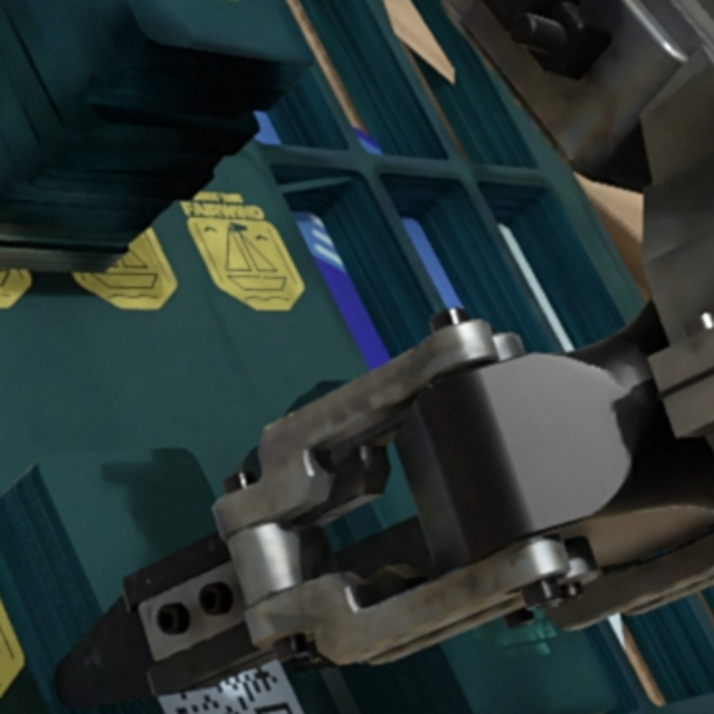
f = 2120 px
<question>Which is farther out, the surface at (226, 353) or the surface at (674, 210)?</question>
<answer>the surface at (226, 353)</answer>
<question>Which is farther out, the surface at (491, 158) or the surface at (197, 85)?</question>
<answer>the surface at (491, 158)</answer>
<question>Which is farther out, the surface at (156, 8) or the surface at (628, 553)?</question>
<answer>the surface at (156, 8)</answer>
